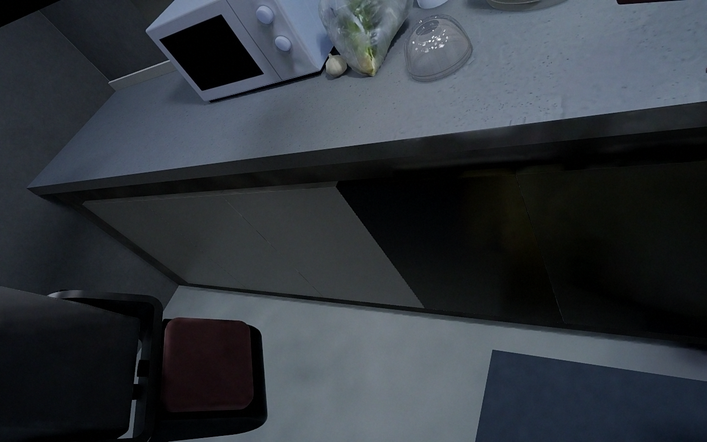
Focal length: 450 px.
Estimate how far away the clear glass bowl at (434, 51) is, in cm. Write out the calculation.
Physical span ≈ 11.9 cm
Opposite edges: (405, 60), (462, 28)
Apparent span = √((462 − 405)² + (60 − 28)²) = 65 px
Distance = focal length × physical span / apparent span = 450 × 11.9 / 65 = 82.4 cm
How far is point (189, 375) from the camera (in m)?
0.101
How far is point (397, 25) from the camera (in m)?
0.994
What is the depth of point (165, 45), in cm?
120.8
